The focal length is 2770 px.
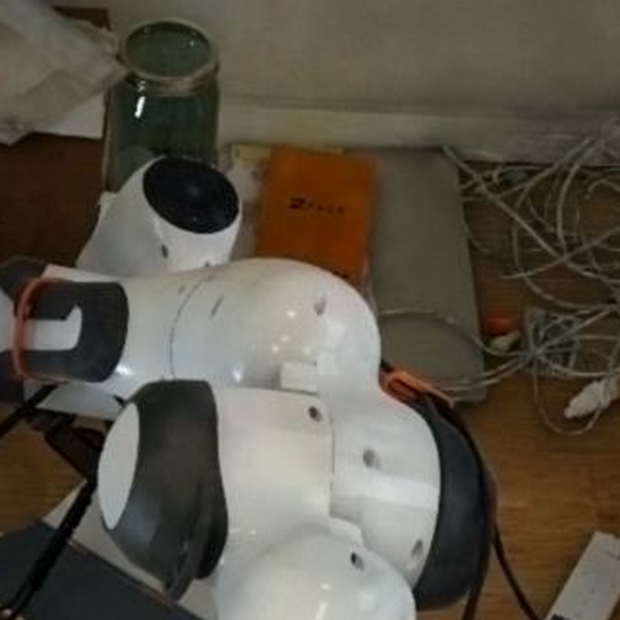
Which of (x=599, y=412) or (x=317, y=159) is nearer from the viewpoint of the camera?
(x=599, y=412)

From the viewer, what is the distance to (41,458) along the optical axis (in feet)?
7.319

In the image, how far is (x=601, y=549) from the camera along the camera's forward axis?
2192mm

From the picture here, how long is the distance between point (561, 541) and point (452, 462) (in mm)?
743

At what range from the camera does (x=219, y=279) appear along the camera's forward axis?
5.232 ft

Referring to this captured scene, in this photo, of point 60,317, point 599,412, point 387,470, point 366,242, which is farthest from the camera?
point 366,242

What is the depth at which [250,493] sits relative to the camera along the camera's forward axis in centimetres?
143.8

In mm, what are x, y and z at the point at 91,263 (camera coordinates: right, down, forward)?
(-152, -32, 1935)

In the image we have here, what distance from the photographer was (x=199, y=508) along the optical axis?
1425 mm

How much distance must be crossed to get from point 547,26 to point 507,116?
99 millimetres

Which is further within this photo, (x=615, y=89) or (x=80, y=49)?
(x=615, y=89)

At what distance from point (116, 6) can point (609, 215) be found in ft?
1.576

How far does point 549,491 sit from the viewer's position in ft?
7.388

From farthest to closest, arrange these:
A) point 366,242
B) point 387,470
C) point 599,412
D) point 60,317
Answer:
point 366,242
point 599,412
point 60,317
point 387,470

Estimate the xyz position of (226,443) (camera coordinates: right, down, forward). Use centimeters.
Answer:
(-4.3, 6.9, 144.7)

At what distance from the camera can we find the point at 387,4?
2.420 m

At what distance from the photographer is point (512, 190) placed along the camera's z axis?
8.103 ft

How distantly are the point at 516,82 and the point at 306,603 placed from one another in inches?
46.26

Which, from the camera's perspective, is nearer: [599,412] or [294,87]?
[599,412]

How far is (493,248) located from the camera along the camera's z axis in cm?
245.1

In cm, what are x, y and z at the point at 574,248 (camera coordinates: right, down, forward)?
(23.5, -5.5, 246.0)

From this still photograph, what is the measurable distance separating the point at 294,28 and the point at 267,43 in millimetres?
29

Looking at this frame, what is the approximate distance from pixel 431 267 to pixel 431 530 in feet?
3.090
